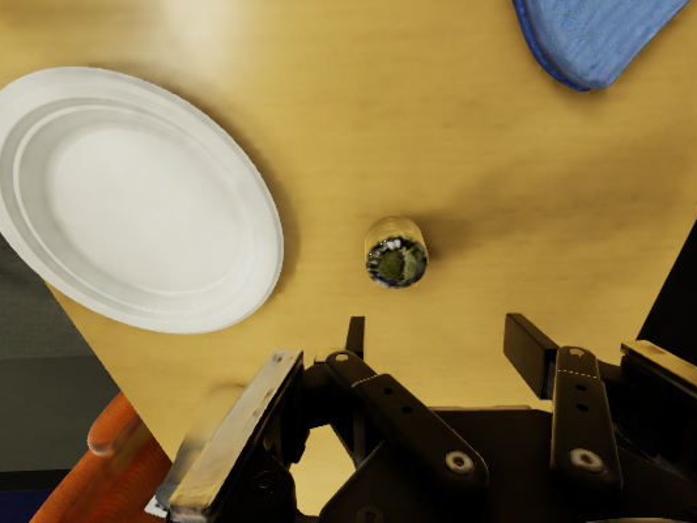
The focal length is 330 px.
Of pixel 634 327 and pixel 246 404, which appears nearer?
pixel 246 404

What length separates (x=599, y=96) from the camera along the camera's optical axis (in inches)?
6.77

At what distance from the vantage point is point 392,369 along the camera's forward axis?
11.55 inches

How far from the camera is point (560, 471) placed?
0.06m

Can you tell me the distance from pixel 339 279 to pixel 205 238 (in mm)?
94

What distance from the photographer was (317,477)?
15.69 inches

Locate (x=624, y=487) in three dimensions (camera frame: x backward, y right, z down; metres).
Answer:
(-0.064, 0.057, 0.046)

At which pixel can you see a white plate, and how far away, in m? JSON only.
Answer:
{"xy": [185, 213], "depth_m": 0.220}

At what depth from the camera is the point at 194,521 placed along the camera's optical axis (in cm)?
6.2

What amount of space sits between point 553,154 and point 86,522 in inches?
32.39

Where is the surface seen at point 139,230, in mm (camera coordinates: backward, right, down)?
(-228, -137, -20)

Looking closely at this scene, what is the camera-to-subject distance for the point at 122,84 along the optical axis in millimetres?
168

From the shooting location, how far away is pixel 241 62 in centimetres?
17.5

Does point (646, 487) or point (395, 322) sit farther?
point (395, 322)

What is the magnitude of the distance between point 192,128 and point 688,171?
0.948 feet

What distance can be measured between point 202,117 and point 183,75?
0.03 metres

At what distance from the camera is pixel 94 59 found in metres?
0.18

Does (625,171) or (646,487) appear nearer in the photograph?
(646,487)
